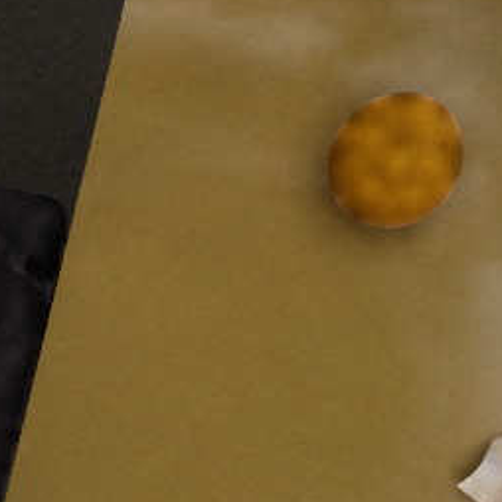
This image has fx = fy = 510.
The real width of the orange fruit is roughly 6.9 cm.
